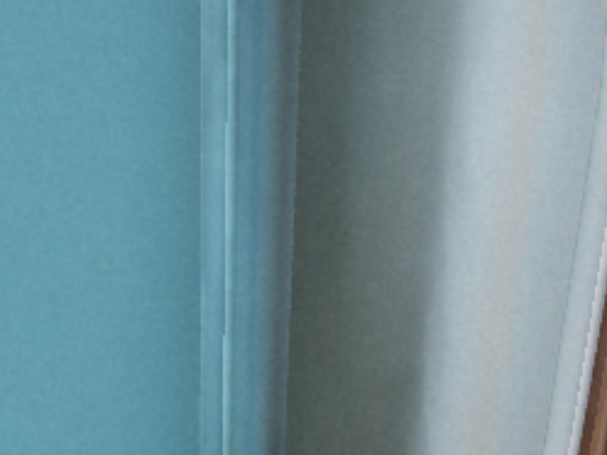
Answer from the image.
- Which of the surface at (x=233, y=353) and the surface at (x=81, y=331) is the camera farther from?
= surface at (x=81, y=331)
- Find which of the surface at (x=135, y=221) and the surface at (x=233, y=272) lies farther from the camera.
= surface at (x=135, y=221)
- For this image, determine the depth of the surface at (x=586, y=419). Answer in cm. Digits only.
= 12.2
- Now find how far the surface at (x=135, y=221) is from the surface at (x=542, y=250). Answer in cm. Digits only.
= 3.5
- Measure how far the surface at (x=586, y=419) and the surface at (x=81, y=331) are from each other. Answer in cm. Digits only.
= 4.6
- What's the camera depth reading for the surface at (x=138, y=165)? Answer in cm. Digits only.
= 12.6
